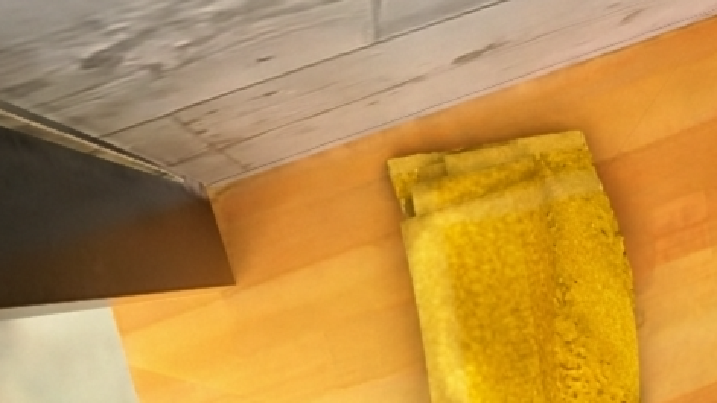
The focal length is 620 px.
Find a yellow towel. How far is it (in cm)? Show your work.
Position in the image: (559, 376)
Edges: (423, 346), (634, 316)
Size in the image = √((634 − 423)² + (346 − 316)²) = 213 px
Actual size ≈ 9.3 cm
Distance = focal length × actual size ÷ size in the image = 620 × 9.3 ÷ 213 = 27.1 cm
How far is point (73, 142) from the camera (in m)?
0.17
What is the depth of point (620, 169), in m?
0.31
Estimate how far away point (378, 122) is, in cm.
28.8
